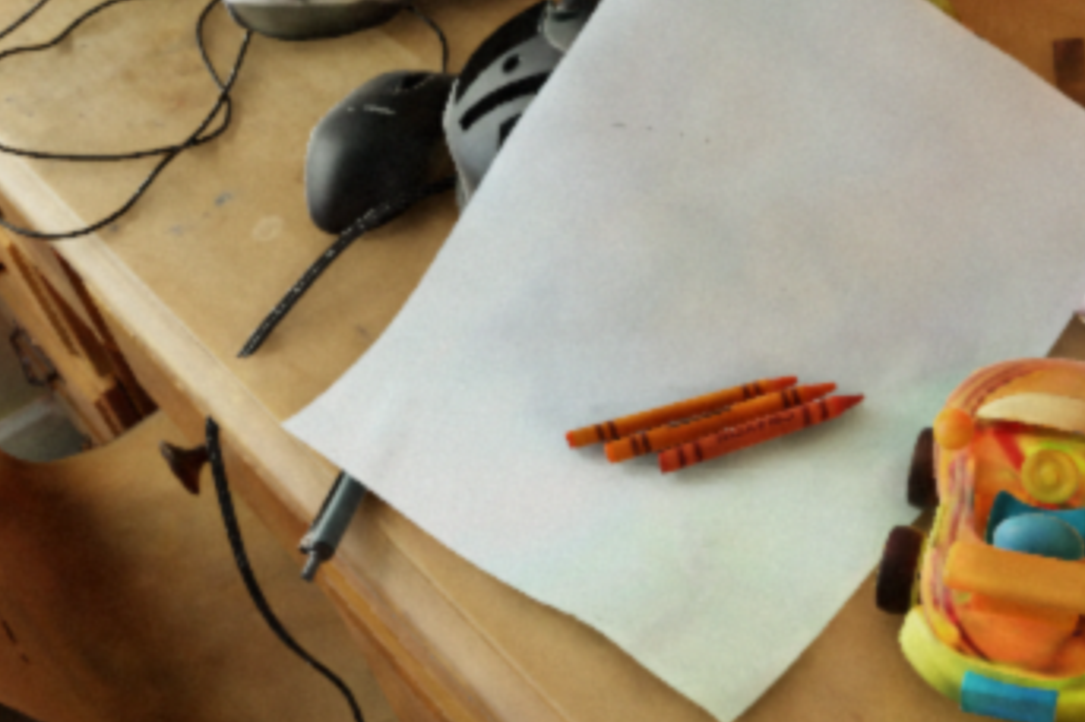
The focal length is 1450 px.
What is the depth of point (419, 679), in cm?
52.3
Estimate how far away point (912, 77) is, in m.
0.551
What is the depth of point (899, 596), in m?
0.451
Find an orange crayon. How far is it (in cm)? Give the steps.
Position in the image: (767, 406)
Opposite edges: (607, 454), (834, 386)
Size in pixels = √((834 - 607)² + (454 - 386)²) = 237 px
Real size ≈ 8.6 cm
Distance = focal length × real size / size in pixels = 1450 × 8.6 / 237 = 52.6 cm
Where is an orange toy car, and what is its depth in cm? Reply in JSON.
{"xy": [1035, 647], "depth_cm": 40.7}
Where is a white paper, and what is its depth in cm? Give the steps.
Position in the image: (789, 17)
Opposite edges: (518, 588), (940, 9)
Size in pixels = √((940 - 518)² + (588 - 9)²) = 716 px
Real size ≈ 26.4 cm
Distance = focal length × real size / size in pixels = 1450 × 26.4 / 716 = 53.5 cm
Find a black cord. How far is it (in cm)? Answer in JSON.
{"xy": [210, 438], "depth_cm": 58.7}
